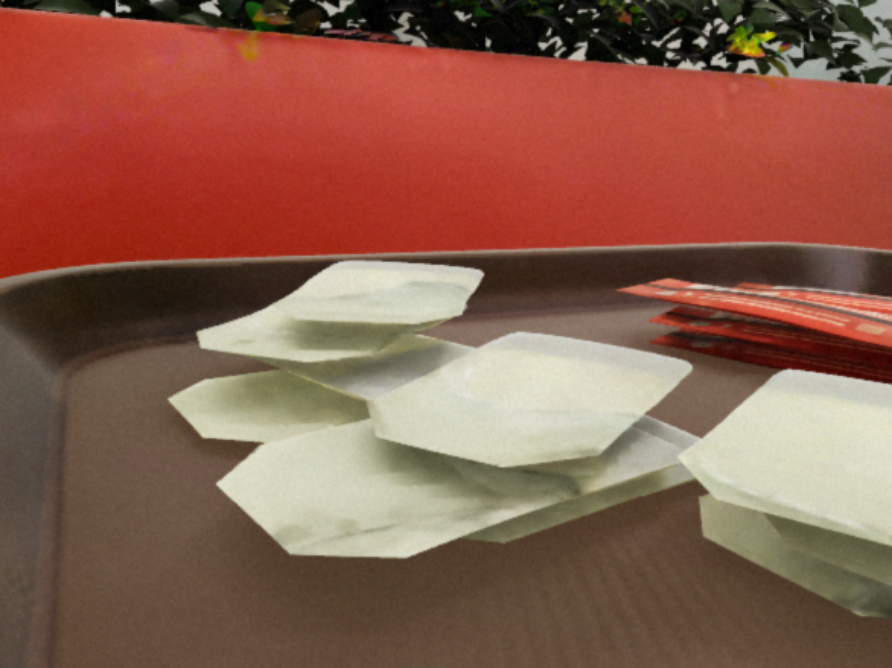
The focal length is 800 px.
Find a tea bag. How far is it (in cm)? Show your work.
Pixel: (367, 280)
Endpoints: (292, 292), (473, 292)
Size in pixels = 473 - 292 = 181 px
Real size ≈ 3.7 cm
Depth = focal length * real size / size in pixels = 800 * 3.7 / 181 = 16.4 cm
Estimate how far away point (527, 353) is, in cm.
14.1
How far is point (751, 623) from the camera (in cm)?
9.4
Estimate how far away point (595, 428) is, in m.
0.109
